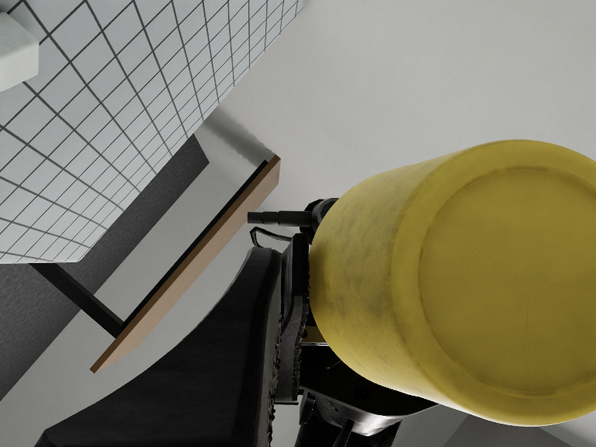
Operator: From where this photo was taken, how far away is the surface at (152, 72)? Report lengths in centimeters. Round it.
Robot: Depth: 59 centimeters.
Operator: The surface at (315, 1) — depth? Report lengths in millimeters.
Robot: I'd say 850 millimeters.
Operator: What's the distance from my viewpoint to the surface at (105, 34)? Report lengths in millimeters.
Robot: Around 463 millimeters.
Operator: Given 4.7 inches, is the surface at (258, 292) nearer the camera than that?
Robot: Yes
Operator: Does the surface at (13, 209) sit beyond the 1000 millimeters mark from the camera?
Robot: No
